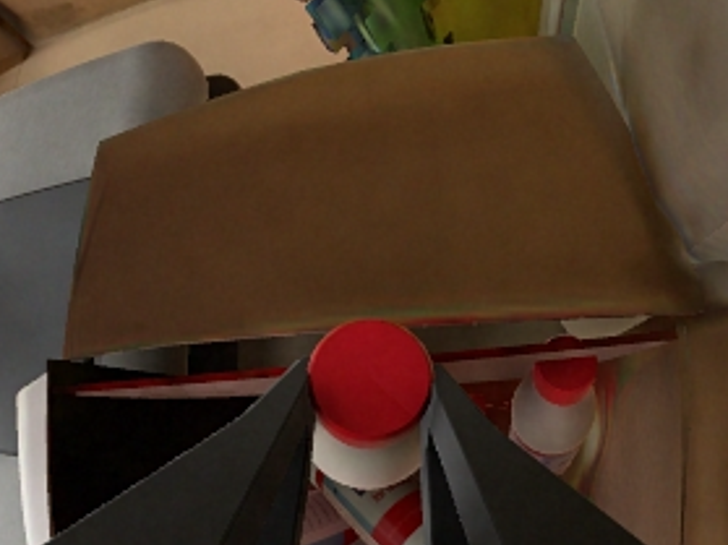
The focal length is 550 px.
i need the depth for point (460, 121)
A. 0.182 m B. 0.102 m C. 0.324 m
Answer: A
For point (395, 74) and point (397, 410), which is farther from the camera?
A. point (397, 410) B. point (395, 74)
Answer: B
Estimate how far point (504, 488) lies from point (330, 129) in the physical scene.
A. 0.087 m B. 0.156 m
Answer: B
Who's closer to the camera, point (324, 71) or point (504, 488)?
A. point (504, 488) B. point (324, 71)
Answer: A
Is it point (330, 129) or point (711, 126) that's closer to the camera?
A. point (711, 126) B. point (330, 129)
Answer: A
